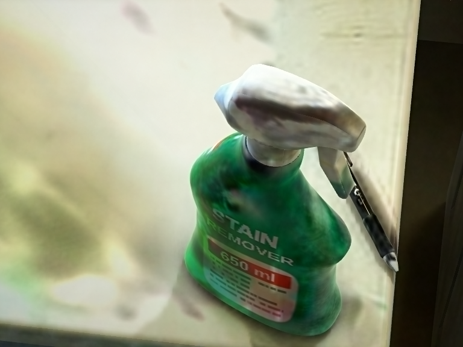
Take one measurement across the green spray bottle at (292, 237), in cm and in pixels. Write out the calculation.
Actual size ≈ 10.9 cm
Opposite edges: (196, 222), (350, 246)
Size in the image = √((350 - 196)² + (246 - 222)²) = 156 px
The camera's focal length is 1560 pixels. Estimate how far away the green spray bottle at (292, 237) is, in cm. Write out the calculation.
Depth = focal length × actual size / size in the image = 1560 × 10.9 / 156 = 109.0 cm
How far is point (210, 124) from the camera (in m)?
1.194
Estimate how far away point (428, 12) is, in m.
2.317
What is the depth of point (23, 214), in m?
1.156
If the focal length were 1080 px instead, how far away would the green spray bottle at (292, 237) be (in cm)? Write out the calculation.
Depth = focal length × actual size / size in the image = 1080 × 10.9 / 156 = 75.5 cm
